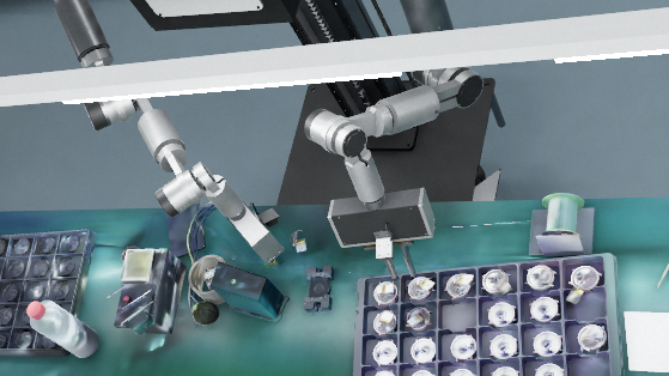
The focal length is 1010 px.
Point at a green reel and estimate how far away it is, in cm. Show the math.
Location: (563, 222)
Opposite edges: (560, 256), (564, 193)
Size in the image = sqrt((564 - 560)**2 + (256 - 193)**2) = 63 px
True size ~ 11.0 cm
Distance = focal length * true size / size in the image = 1010 * 11.0 / 63 = 176.3 cm
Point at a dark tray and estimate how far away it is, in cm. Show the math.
Location: (581, 375)
Opposite edges: (354, 349), (622, 342)
Size in the image = sqrt((622 - 354)**2 + (349 - 342)**2) = 268 px
True size ~ 45.0 cm
Distance = focal length * true size / size in the image = 1010 * 45.0 / 268 = 169.6 cm
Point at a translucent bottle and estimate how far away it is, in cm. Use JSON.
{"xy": [54, 323], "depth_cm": 198.5}
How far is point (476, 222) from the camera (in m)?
1.847
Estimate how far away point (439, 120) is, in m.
2.473
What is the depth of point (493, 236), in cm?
182.1
